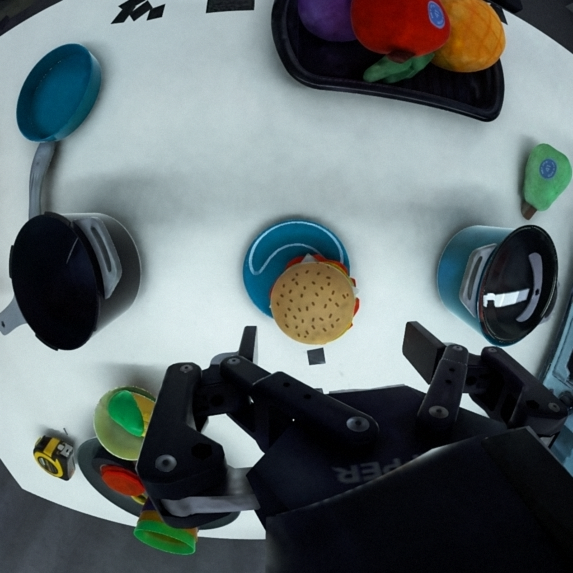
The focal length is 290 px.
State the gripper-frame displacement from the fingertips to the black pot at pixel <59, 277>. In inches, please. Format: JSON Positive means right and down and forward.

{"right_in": -10.3, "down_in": -0.6, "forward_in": 3.7}

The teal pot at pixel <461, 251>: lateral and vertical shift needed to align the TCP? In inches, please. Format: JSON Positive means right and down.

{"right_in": 5.7, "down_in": -1.6}

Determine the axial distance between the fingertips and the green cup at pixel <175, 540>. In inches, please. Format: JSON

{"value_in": 0.5}

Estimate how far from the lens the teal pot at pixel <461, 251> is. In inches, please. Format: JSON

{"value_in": 9.4}

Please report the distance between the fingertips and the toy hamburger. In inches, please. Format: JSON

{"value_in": 1.9}

